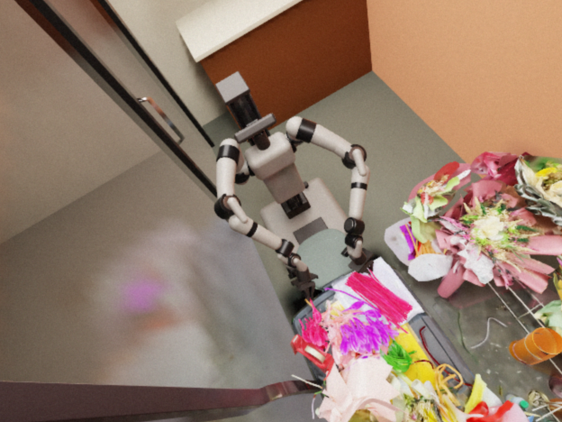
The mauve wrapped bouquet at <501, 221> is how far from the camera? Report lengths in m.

1.48 m

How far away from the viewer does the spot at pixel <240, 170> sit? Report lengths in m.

1.51 m

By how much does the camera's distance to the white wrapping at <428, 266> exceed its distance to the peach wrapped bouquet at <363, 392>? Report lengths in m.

0.52 m

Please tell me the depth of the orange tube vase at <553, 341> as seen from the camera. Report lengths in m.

1.50 m

